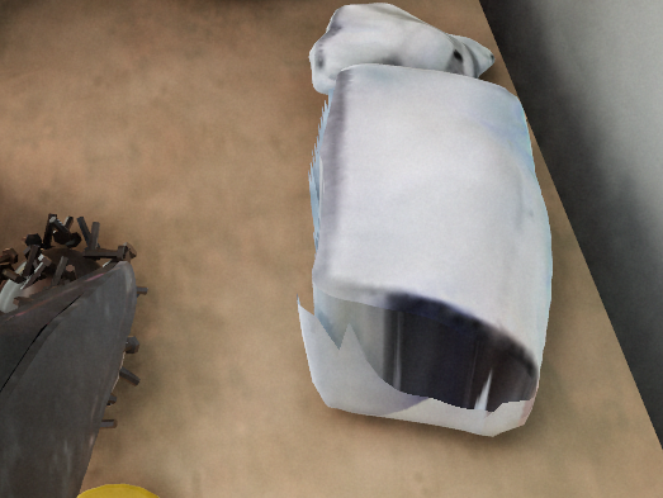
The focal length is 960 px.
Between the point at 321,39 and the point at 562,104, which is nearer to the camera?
the point at 321,39

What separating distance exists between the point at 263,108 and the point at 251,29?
40 mm

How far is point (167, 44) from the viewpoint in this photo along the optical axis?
33.8 cm

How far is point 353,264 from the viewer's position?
20.6cm

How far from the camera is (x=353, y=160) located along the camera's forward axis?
23.6 cm

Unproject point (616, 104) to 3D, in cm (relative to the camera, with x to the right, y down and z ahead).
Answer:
(8.9, -4.5, 29.9)

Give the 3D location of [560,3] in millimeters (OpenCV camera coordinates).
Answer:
(81, -86, 336)

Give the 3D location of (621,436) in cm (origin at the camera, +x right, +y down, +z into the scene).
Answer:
(7.3, 4.7, 24.1)

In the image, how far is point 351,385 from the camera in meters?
0.227

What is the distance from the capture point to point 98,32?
34.4cm

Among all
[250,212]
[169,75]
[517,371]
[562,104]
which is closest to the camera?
[517,371]

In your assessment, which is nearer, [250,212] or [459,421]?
[459,421]

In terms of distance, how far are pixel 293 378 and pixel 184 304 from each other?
0.039 meters

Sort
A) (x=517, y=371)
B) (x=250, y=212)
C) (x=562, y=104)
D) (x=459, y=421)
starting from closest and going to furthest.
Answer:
(x=517, y=371)
(x=459, y=421)
(x=250, y=212)
(x=562, y=104)

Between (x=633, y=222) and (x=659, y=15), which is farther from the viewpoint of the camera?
(x=633, y=222)

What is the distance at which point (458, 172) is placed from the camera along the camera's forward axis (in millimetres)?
233

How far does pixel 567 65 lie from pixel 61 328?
27.1cm

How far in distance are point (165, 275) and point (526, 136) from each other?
11.1 centimetres

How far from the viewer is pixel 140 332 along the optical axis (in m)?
0.265

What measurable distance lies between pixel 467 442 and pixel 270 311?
2.58 inches

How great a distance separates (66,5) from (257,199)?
122mm

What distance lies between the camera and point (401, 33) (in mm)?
299

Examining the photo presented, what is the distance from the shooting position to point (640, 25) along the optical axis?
273 mm
